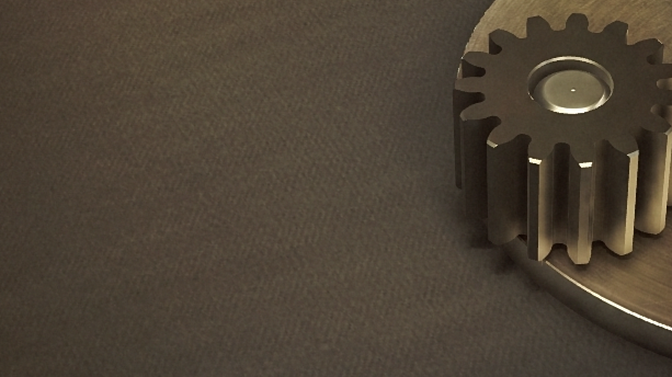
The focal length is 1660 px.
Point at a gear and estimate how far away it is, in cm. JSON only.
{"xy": [577, 171], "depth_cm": 28.7}
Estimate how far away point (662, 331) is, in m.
0.293
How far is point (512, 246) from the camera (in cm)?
31.4
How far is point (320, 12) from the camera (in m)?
0.377
